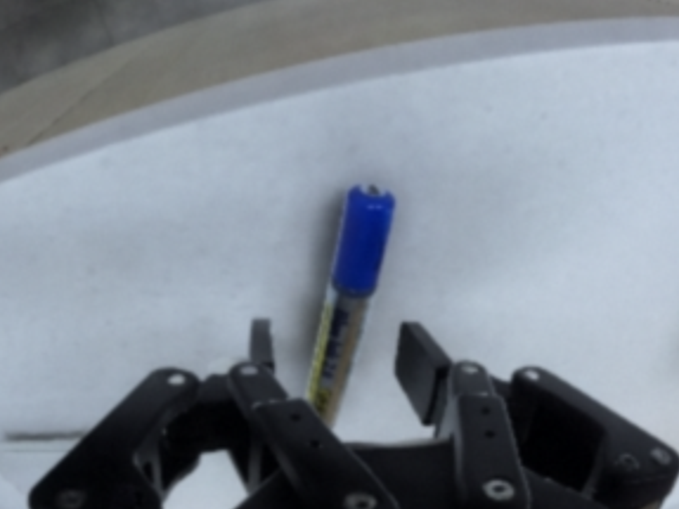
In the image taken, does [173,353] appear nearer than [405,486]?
No

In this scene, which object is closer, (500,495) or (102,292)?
(500,495)

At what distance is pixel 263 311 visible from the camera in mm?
193

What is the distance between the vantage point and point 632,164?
0.577 ft

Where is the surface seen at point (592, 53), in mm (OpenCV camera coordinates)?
(97, -71, 147)

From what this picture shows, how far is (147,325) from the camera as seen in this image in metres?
0.190

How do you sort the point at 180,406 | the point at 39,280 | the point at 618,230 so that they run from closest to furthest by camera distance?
the point at 180,406, the point at 39,280, the point at 618,230

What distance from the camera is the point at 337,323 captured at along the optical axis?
17.8 cm

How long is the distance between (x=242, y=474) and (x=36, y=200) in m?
0.125

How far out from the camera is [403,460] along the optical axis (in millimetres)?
92

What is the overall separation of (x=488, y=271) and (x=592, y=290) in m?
0.066

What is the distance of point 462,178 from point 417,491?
117 mm

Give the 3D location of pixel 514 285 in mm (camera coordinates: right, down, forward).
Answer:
(79, 14, 203)

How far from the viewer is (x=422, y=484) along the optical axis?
8.5 cm

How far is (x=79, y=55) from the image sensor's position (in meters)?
0.837

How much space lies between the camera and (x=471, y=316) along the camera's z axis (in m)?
0.210

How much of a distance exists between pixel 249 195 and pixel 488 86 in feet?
0.303
